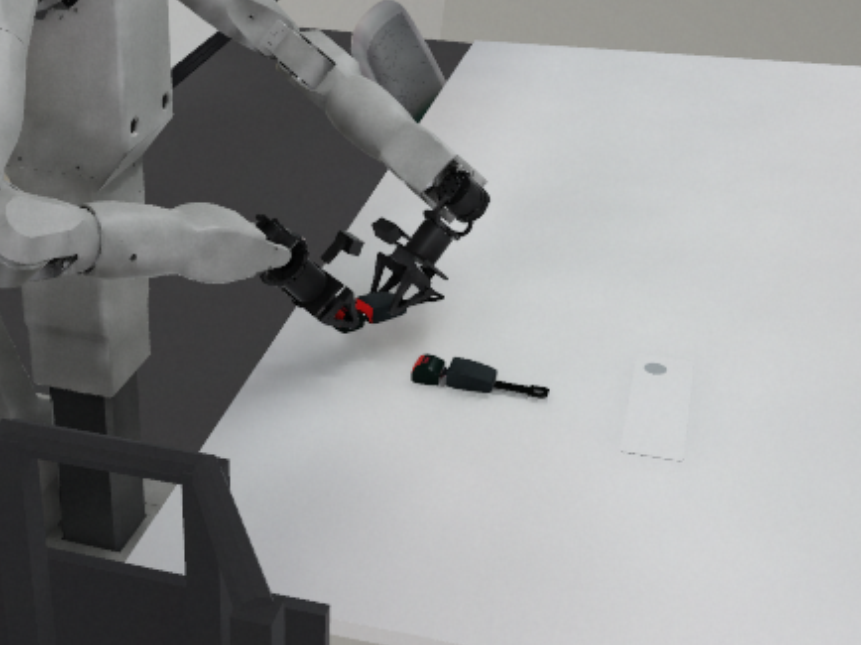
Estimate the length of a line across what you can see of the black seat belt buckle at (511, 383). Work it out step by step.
Real span ≈ 15.8 cm
Edge pixels: (448, 371), (549, 391)
Span in the image = √((549 - 448)² + (391 - 371)²) = 103 px
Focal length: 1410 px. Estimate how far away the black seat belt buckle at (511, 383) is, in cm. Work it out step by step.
Depth = focal length × real span / span in the image = 1410 × 15.8 / 103 = 216.3 cm
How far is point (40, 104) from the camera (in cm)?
220.8
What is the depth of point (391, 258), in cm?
227.9
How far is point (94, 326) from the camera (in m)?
2.362
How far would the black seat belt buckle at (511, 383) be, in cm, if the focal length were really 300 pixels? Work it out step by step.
Depth = focal length × real span / span in the image = 300 × 15.8 / 103 = 46.0 cm
